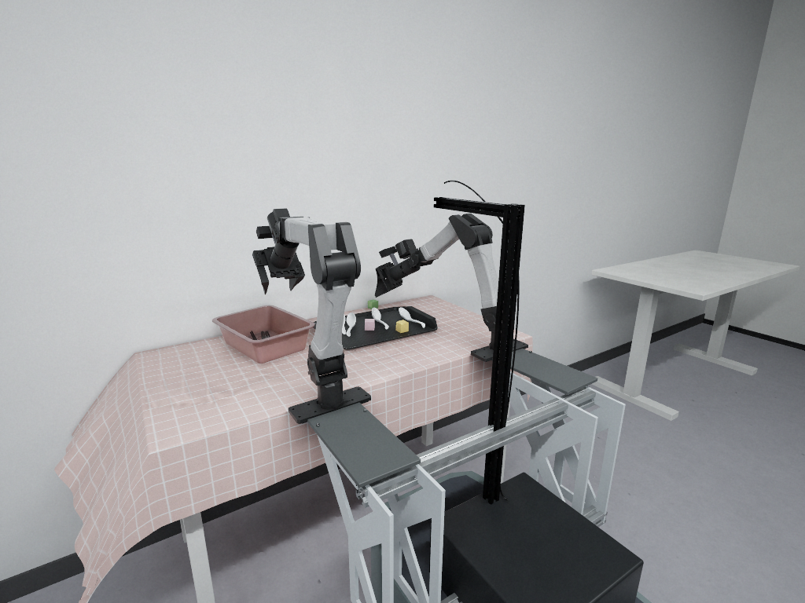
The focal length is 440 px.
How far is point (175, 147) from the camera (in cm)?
133.4
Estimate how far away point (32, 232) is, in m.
1.198
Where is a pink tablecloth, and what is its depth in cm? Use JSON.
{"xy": [192, 460], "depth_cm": 98.4}
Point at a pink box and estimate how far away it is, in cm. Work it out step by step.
Pixel: (292, 334)
Edges: (226, 343), (312, 322)
Apparent size = sqrt((312 - 226)^2 + (343 - 322)^2) = 89 px
True size: about 29.6 cm
Depth = focal length * true size / apparent size = 440 * 29.6 / 89 = 146.3 cm
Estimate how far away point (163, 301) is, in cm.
142.2
